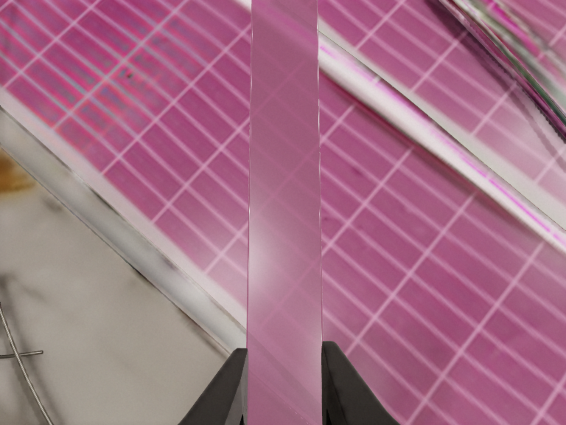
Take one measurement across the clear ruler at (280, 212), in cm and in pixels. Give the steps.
True span ~ 1.9 cm
Edges: (248, 212), (321, 212)
Span in pixels = 321 - 248 = 73 px
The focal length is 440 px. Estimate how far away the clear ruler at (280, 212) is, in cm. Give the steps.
Distance from the camera = focal length * true span / span in pixels = 440 * 1.9 / 73 = 11.5 cm
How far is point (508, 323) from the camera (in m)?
0.163
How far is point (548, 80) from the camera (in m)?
0.189
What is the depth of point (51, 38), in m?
0.203
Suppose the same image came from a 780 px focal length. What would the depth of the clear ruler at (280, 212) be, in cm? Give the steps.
Distance from the camera = focal length * true span / span in pixels = 780 * 1.9 / 73 = 20.3 cm
